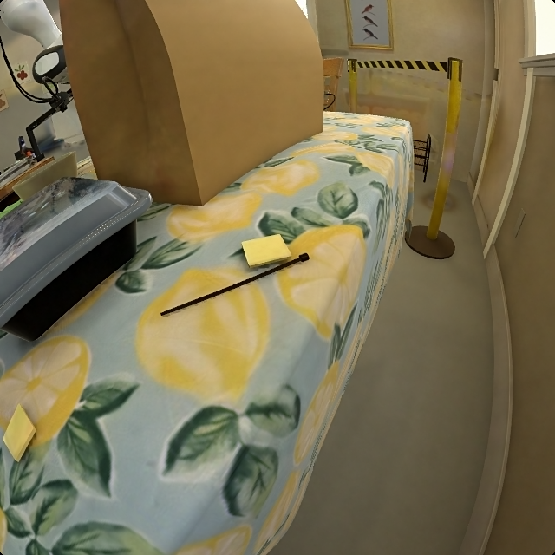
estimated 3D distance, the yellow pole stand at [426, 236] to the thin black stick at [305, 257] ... 1.497 m
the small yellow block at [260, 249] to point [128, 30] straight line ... 0.250 m
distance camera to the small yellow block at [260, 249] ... 0.160 m
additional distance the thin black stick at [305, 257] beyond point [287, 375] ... 0.045 m
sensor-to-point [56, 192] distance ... 0.183 m
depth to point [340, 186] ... 0.229 m
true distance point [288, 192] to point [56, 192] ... 0.220 m
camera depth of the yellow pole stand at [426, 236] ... 1.372 m
